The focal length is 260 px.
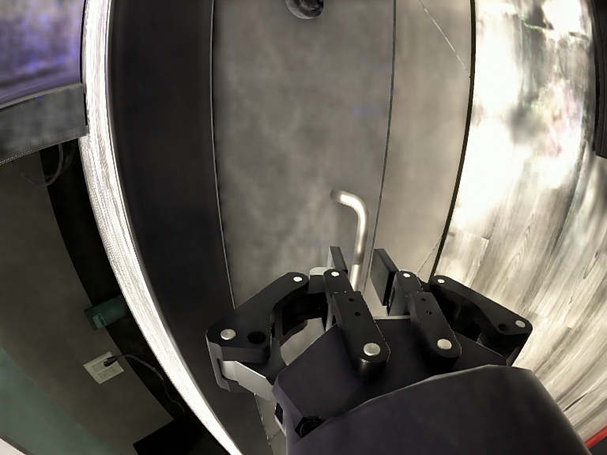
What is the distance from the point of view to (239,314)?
0.091 meters

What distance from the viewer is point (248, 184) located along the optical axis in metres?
0.116

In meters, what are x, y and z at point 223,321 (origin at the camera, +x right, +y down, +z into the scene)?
(-0.029, 0.034, 0.086)

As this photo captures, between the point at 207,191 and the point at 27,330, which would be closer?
the point at 207,191

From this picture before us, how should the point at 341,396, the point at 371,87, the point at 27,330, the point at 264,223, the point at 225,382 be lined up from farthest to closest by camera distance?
the point at 27,330 → the point at 371,87 → the point at 264,223 → the point at 225,382 → the point at 341,396

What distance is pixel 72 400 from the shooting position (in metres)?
0.504

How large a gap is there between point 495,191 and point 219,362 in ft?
2.654

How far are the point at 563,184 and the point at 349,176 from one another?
2.421 feet

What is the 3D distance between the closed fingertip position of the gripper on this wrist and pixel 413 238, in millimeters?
283

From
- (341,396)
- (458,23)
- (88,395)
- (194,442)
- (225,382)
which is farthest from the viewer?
(194,442)

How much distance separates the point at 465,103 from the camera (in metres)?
0.522

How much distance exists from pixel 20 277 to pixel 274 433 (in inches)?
27.29

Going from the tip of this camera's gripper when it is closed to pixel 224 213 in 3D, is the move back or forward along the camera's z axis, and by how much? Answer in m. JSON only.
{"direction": "back", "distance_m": 0.061}

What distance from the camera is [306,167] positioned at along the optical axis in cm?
14.3

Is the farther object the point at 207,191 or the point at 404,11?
the point at 404,11

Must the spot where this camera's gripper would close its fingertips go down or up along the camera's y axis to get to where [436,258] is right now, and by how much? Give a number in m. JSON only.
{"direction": "down", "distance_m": 0.082}

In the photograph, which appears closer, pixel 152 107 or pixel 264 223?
pixel 152 107

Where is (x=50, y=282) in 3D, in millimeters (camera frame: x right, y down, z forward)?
(-658, 143, 442)

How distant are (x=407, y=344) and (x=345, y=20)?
0.174 m

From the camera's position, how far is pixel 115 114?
55 millimetres

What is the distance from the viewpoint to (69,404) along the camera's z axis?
49.3cm

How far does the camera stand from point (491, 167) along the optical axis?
603 mm

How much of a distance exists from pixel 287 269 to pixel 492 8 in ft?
2.847

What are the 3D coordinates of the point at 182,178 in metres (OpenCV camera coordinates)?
(-0.040, -0.016, 0.079)

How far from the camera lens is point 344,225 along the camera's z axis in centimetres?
20.1

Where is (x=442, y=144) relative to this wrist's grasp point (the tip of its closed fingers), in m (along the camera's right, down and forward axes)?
(0.212, -0.170, 0.229)
